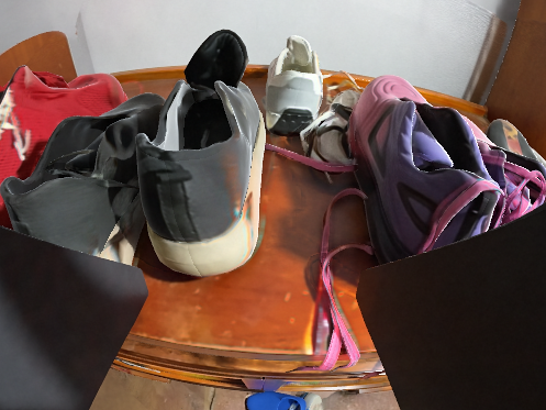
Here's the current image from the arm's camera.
Q1. I'd like the distance from the camera to the grey black sneaker @ (202, 187).
A: 52 cm B: 94 cm C: 28 cm D: 15 cm
A1. D

Q2. I'd like the distance from the camera to the pink purple sneaker @ (400, 174).
A: 42 cm B: 14 cm C: 29 cm D: 20 cm
A2. D

Q3. I'd like the distance from the camera to the spot at (200, 390).
A: 64 cm B: 109 cm
A3. A

Q4. I'd like the distance from the camera to the white sneaker @ (290, 107).
A: 18 cm B: 31 cm
A4. B

Q5. I'd like the distance from the camera to the spot at (114, 164).
A: 9 cm B: 4 cm C: 36 cm D: 18 cm
A5. D

